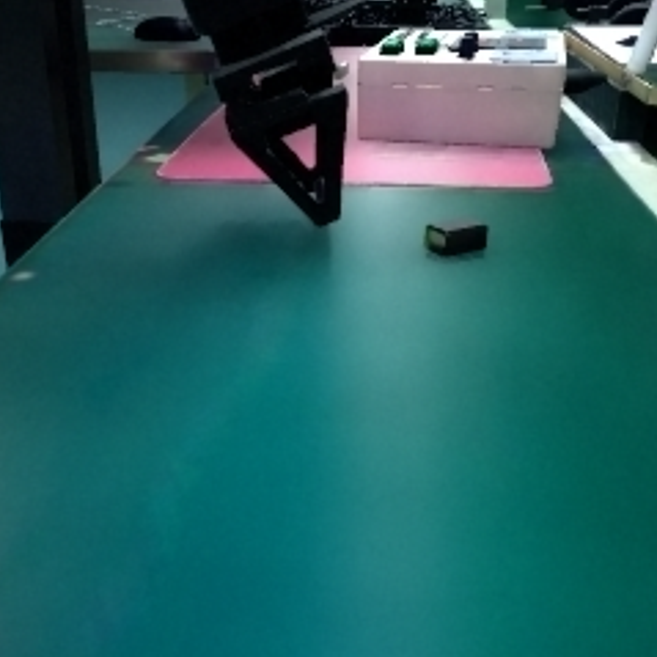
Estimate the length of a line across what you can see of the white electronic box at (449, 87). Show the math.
Actual span ≈ 20.7 cm
Endpoints: (357, 87), (596, 87)
Span in the image = 596 - 357 = 239 px
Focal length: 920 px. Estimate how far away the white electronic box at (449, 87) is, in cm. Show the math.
Distance from the camera = focal length · actual span / span in the image = 920 · 20.7 / 239 = 79.7 cm
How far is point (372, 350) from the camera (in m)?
0.44
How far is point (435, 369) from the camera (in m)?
0.42
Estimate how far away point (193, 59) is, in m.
1.30
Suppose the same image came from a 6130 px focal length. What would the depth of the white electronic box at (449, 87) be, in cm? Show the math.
Distance from the camera = focal length · actual span / span in the image = 6130 · 20.7 / 239 = 530.9 cm
